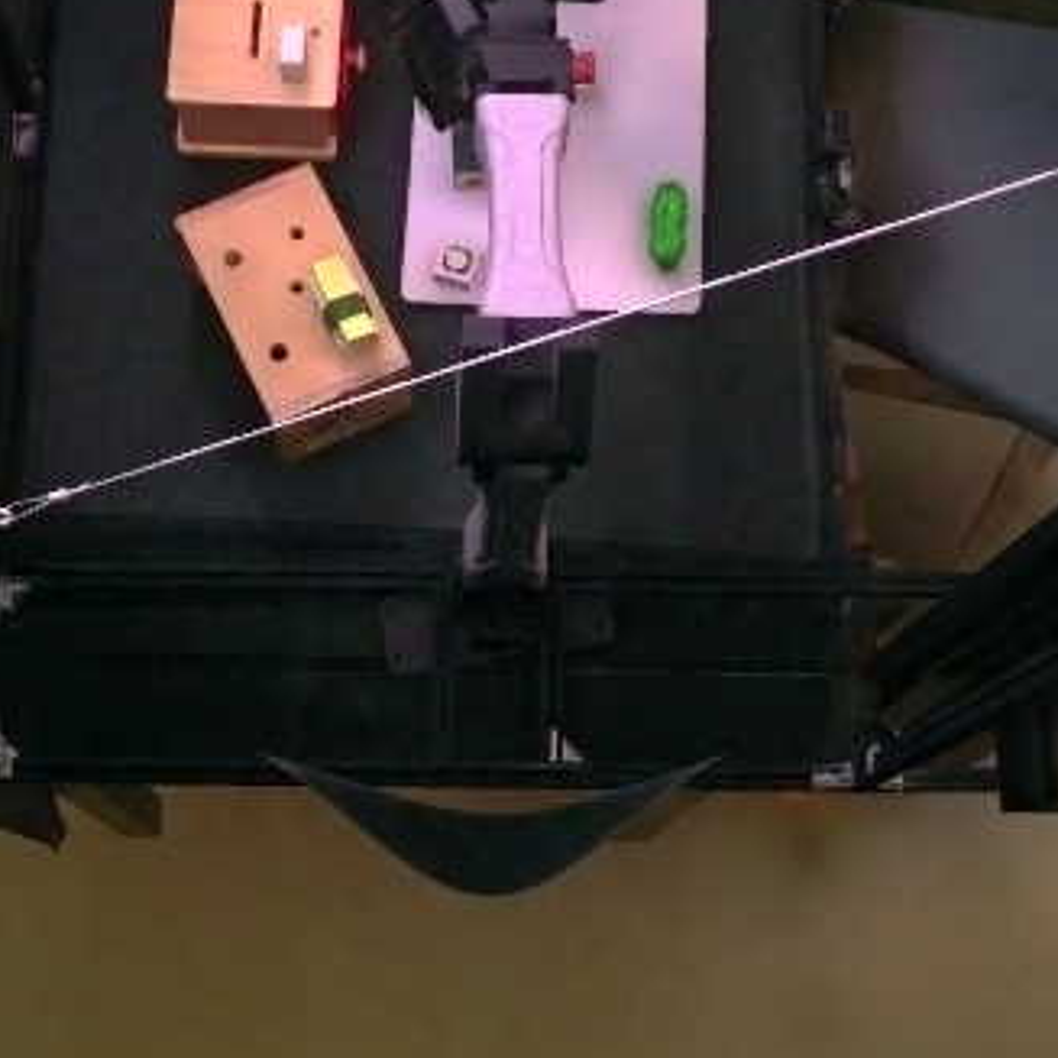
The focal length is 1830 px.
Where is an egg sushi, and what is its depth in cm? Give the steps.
Position in the image: (360, 334)
Edge pixels: (323, 261), (361, 348)
Size in pixels = sqrt((361 - 323)^2 + (348 - 261)^2) = 95 px
True size: about 8.1 cm
Distance = focal length * true size / size in pixels = 1830 * 8.1 / 95 = 156.0 cm
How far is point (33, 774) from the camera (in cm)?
153.0
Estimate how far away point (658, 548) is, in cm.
162.3
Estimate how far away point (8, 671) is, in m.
1.575
